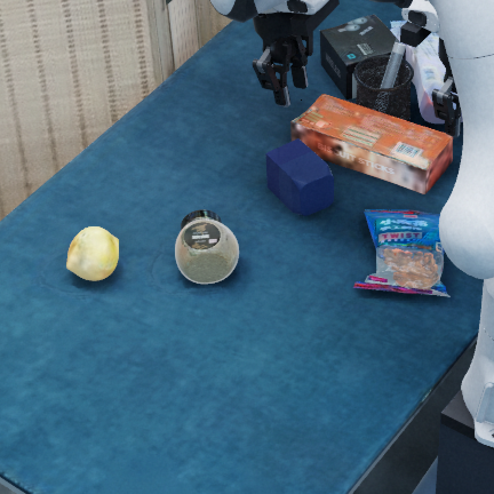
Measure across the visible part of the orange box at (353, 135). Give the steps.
Actual size ≈ 23.7 cm
Endpoints: (298, 117), (447, 168)
Apparent size = √((447 − 298)² + (168 − 117)²) = 157 px
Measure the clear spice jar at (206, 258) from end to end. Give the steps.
Actual size ≈ 9.2 cm
Endpoints: (206, 218), (206, 283)
Apparent size = 283 − 218 = 65 px
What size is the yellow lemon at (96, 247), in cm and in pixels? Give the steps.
Actual size ≈ 7.7 cm
Endpoints: (82, 277), (106, 229)
Apparent size = √((106 − 82)² + (277 − 229)²) = 54 px
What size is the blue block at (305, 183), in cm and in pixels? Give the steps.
Actual size ≈ 11.7 cm
Endpoints: (272, 151), (328, 206)
Apparent size = √((328 − 272)² + (206 − 151)²) = 78 px
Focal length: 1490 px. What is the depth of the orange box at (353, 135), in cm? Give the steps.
Distance = focal length × actual size ÷ apparent size = 1490 × 23.7 ÷ 157 = 224.9 cm
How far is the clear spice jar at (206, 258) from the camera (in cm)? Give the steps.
Distance = focal length × actual size ÷ apparent size = 1490 × 9.2 ÷ 65 = 210.9 cm
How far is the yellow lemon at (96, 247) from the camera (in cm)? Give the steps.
Distance = focal length × actual size ÷ apparent size = 1490 × 7.7 ÷ 54 = 212.5 cm
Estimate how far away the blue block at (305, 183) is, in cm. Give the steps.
Distance = focal length × actual size ÷ apparent size = 1490 × 11.7 ÷ 78 = 223.5 cm
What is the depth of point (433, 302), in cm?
205.6
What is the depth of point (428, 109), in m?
2.273
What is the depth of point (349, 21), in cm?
255.1
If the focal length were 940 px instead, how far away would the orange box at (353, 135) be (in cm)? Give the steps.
Distance = focal length × actual size ÷ apparent size = 940 × 23.7 ÷ 157 = 141.9 cm
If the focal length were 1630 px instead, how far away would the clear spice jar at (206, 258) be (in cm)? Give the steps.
Distance = focal length × actual size ÷ apparent size = 1630 × 9.2 ÷ 65 = 230.7 cm
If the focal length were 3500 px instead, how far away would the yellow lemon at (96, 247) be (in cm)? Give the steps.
Distance = focal length × actual size ÷ apparent size = 3500 × 7.7 ÷ 54 = 499.1 cm
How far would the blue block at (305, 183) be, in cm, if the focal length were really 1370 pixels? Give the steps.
Distance = focal length × actual size ÷ apparent size = 1370 × 11.7 ÷ 78 = 205.5 cm
